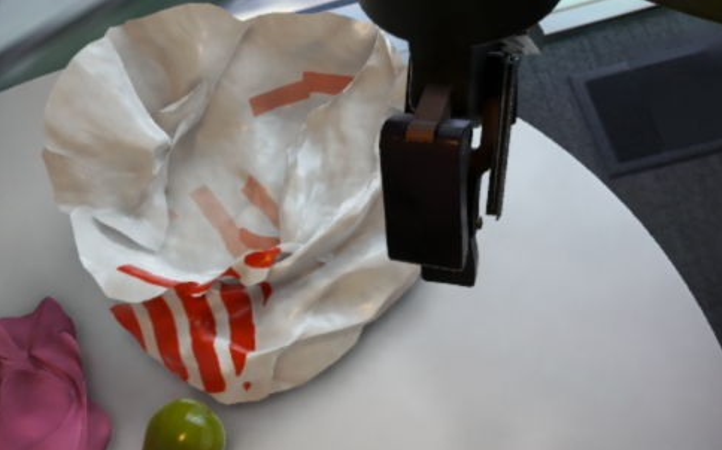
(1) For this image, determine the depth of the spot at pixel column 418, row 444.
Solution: About 787 mm
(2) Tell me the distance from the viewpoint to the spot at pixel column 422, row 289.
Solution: About 860 mm
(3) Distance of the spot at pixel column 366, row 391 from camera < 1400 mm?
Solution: Yes
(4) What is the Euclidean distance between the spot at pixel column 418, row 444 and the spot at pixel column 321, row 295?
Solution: About 143 mm
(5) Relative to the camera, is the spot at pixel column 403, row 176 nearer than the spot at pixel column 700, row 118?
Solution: Yes
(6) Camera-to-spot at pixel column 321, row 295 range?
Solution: About 806 mm
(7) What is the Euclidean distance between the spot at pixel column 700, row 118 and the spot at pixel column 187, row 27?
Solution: About 1209 mm
